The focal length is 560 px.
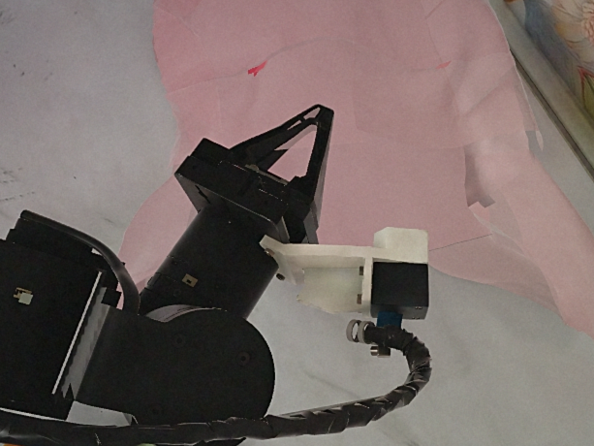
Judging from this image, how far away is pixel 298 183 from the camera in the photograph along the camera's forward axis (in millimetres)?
326

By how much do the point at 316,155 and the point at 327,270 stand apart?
75 millimetres

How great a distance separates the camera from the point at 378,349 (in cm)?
29.1

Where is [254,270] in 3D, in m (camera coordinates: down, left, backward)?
(0.026, 0.023, -0.306)

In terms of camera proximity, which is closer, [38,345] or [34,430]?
[34,430]

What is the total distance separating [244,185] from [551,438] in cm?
35.0

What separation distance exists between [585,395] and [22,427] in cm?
44.1

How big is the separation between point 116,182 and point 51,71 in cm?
14.4

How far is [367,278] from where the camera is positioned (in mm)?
292

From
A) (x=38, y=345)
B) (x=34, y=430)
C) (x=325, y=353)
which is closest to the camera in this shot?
(x=34, y=430)

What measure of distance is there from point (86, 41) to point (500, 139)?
0.428m

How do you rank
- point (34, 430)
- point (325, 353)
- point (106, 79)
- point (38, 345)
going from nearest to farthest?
point (34, 430) < point (38, 345) < point (325, 353) < point (106, 79)

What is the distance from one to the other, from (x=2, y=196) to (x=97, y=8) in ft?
0.715

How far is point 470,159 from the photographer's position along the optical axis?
451 millimetres

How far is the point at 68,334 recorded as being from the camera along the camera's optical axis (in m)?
0.280

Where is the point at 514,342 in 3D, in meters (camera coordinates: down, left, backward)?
(0.105, -0.190, -0.473)

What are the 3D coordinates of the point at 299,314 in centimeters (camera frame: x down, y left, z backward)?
(8.2, -0.3, -49.6)

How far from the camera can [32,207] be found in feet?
1.793

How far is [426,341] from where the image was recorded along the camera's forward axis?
1.575 feet

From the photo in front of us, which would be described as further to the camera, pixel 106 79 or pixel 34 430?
pixel 106 79

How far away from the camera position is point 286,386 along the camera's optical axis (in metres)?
0.480

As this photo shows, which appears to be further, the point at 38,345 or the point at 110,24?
the point at 110,24

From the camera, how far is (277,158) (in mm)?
365
